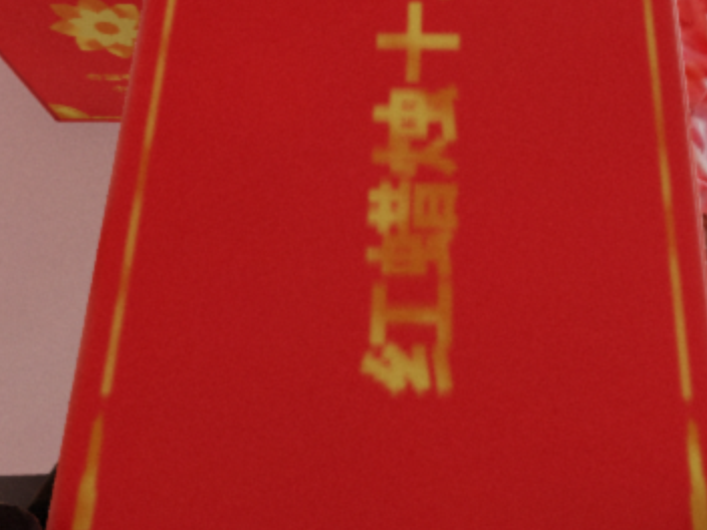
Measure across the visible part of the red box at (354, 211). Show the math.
True size: about 6.2 cm
Edge pixels: (104, 210), (700, 214)
Size in pixels = sqrt((700 - 104)^2 + (214 - 210)^2) = 596 px
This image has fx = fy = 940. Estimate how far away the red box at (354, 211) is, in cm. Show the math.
Depth = focal length * true size / size in pixels = 940 * 6.2 / 596 = 9.8 cm
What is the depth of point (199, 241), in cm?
9.6
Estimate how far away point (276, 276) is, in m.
0.095
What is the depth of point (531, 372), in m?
0.090
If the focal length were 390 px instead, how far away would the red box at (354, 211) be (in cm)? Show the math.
Depth = focal length * true size / size in pixels = 390 * 6.2 / 596 = 4.1 cm
